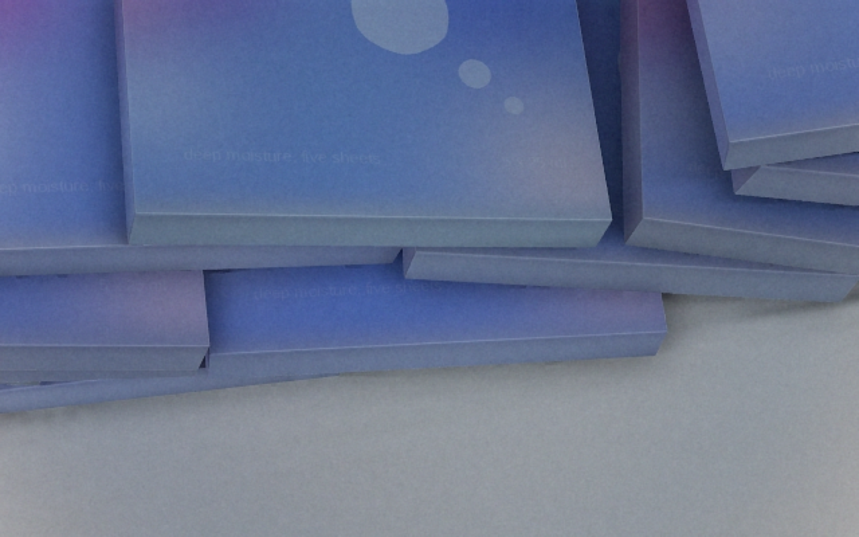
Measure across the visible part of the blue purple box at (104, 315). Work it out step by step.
Real size ≈ 2.9 cm
Endpoints: (104, 272), (104, 370)
Size in the image = 370 - 272 = 98 px
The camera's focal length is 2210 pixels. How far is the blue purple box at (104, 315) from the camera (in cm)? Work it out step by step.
Depth = focal length × real size / size in the image = 2210 × 2.9 / 98 = 65.4 cm
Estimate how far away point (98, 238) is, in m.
0.640
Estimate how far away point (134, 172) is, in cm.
62.9
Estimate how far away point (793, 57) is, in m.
0.635
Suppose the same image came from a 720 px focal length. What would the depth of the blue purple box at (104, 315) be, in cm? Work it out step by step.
Depth = focal length × real size / size in the image = 720 × 2.9 / 98 = 21.3 cm
